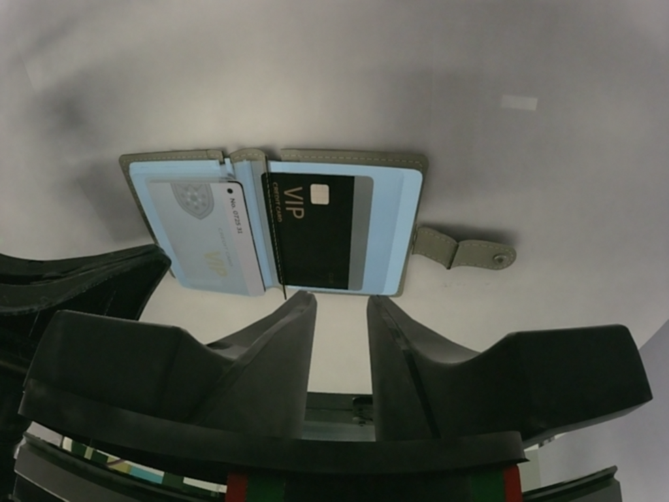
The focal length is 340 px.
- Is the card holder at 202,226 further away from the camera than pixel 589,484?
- yes
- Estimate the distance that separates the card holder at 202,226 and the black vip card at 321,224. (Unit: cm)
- 6.3 centimetres
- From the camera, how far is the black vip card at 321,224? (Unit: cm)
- 17.5 centimetres
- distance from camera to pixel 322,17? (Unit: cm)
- 10.6 centimetres
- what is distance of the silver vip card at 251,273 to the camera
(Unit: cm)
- 19.3 centimetres
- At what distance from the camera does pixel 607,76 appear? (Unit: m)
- 0.101 metres
